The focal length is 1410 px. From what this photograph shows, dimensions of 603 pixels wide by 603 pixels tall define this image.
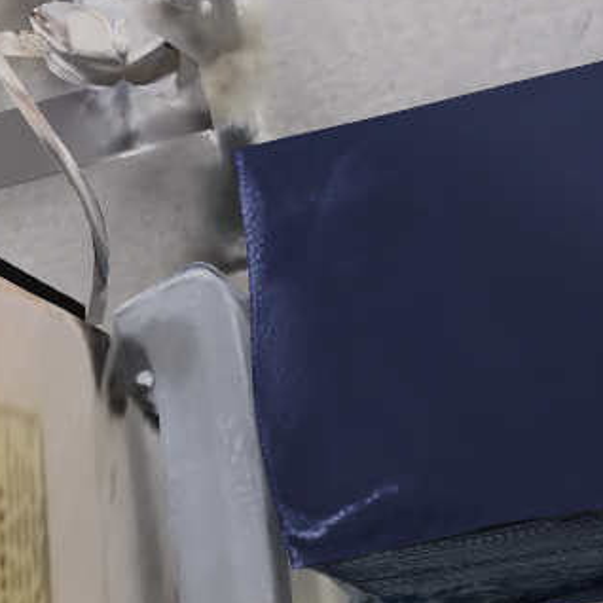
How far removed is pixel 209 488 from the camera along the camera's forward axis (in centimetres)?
29.5

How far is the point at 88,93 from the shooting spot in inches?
16.32

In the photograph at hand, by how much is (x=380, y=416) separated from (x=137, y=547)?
0.207 feet

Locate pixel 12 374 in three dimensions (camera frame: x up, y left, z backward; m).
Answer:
(-0.013, 0.053, -0.257)

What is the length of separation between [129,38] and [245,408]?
12.6 centimetres

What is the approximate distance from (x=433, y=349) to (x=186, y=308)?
5.9cm

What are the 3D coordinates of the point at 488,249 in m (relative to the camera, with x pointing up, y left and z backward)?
(0.010, -0.037, -0.280)

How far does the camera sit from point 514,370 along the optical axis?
27.3cm

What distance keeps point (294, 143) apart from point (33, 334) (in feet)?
0.227

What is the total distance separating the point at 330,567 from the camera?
11.50 inches

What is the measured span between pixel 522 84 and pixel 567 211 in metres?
0.028

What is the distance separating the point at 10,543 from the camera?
244 millimetres

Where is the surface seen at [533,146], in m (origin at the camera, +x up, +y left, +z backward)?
(0.031, -0.046, -0.282)

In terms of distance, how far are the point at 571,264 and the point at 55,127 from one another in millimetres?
193

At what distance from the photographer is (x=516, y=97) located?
0.285 m

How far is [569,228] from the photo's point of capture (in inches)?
10.88

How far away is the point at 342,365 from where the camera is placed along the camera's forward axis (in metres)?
0.282

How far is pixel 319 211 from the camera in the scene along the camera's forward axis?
290mm
